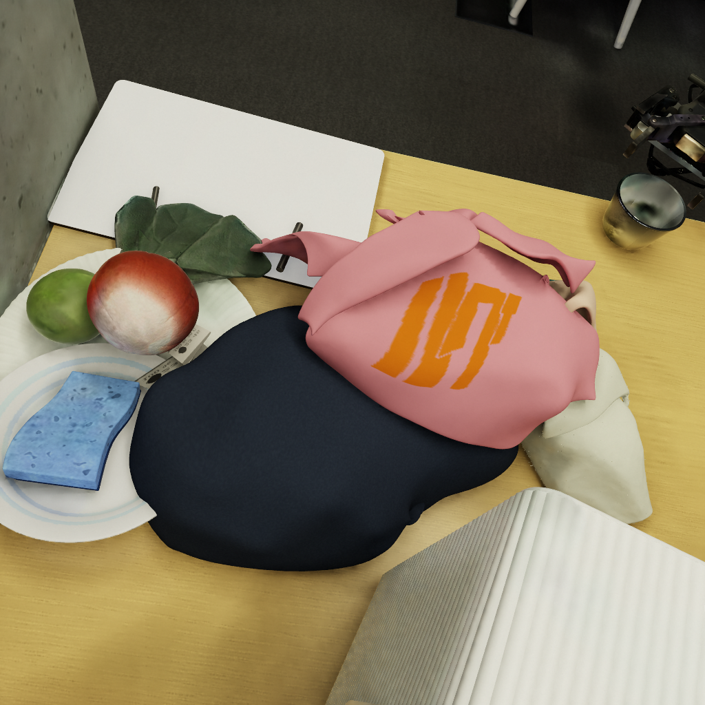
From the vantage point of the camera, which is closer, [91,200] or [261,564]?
[261,564]

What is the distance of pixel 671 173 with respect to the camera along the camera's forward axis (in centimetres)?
85.7

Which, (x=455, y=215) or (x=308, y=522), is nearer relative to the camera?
(x=308, y=522)

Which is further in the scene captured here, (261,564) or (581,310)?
(581,310)

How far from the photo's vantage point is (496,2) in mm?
2103

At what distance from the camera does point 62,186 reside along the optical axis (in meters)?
0.590

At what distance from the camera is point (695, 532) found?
55.3 cm

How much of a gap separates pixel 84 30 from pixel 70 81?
4.580 feet

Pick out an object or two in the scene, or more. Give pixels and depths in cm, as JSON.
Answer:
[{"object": "steel cup", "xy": [648, 211], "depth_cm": 70.2}, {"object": "light blue sponge", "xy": [93, 404], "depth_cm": 47.9}]

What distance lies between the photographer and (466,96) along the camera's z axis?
1.865 meters

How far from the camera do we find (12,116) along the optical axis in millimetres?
474

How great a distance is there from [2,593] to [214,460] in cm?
18.3

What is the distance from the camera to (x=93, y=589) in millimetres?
447

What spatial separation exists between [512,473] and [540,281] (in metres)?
0.175

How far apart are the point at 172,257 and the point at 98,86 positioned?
1.350 metres

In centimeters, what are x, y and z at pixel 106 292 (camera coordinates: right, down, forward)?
(-18.0, -4.4, 44.7)

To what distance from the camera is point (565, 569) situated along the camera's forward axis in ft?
0.766

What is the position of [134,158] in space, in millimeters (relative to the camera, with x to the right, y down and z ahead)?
(-221, -198, 620)
